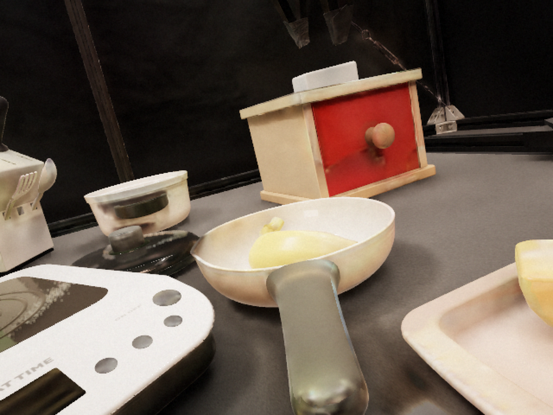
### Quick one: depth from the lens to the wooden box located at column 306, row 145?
37 centimetres

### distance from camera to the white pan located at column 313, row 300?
13 centimetres

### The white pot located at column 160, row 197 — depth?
41 centimetres

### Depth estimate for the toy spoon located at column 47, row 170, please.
43 centimetres

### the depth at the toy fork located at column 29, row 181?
40 centimetres

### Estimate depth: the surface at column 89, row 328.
15 centimetres

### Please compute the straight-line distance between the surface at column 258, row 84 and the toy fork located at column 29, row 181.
38 centimetres

